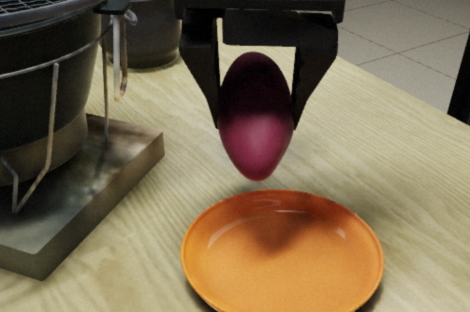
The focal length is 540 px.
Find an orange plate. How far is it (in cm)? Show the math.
Pixel: (291, 258)
Opposite edges: (180, 260), (383, 260)
Size in the image = 383 - 180 = 203 px
Real size ~ 15.1 cm
Distance = focal length * real size / size in the image = 540 * 15.1 / 203 = 40.2 cm
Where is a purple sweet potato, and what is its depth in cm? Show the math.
Pixel: (266, 113)
Opposite edges: (219, 116), (292, 116)
Size in the image = 292 - 219 = 73 px
Real size ~ 5.1 cm
Distance = focal length * real size / size in the image = 540 * 5.1 / 73 = 37.7 cm
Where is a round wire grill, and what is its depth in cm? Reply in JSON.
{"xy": [43, 13], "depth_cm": 31.0}
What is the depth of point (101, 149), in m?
0.488
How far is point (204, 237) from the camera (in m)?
0.430
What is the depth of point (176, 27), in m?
0.678
